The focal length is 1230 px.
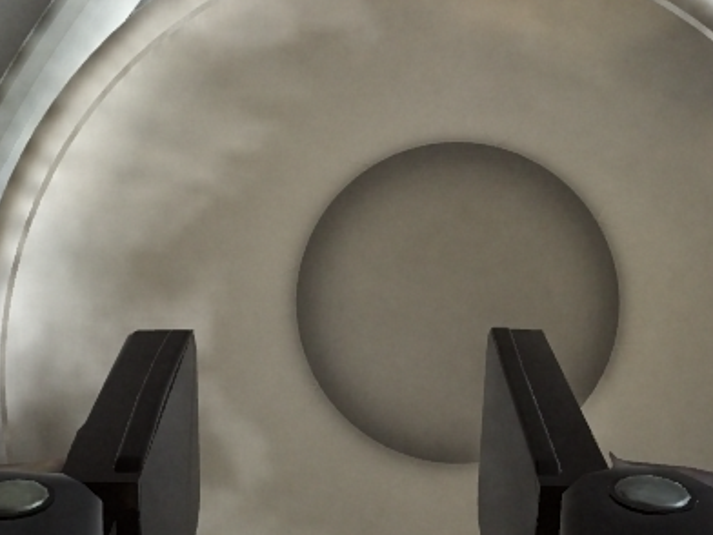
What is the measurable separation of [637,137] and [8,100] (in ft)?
0.39

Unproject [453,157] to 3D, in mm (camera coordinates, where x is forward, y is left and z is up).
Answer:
(228, -18, 20)

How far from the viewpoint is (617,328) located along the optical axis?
226 mm

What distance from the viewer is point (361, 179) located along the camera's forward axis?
230 mm

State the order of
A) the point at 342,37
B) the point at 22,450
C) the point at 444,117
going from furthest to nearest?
the point at 444,117
the point at 342,37
the point at 22,450

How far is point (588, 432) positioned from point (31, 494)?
44 mm

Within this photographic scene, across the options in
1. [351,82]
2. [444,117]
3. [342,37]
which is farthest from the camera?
[444,117]

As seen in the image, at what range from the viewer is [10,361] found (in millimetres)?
121

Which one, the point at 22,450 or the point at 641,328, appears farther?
the point at 641,328

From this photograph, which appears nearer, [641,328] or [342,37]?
[342,37]

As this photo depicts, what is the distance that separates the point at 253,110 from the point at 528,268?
88mm

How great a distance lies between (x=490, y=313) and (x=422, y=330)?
13 millimetres

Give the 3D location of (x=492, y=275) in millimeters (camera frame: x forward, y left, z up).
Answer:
(228, -25, -2)

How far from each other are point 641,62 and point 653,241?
6.1 centimetres

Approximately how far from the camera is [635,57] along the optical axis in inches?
5.19

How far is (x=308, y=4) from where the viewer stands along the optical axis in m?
0.13

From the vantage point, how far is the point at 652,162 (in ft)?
0.54

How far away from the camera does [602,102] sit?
15.8cm

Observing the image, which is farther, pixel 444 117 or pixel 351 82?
pixel 444 117

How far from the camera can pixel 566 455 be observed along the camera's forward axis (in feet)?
0.31

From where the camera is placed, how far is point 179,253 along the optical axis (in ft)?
0.54

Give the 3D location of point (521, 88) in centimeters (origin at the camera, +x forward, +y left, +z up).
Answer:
(17.2, -2.3, 2.5)

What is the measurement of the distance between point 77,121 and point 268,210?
0.08 m
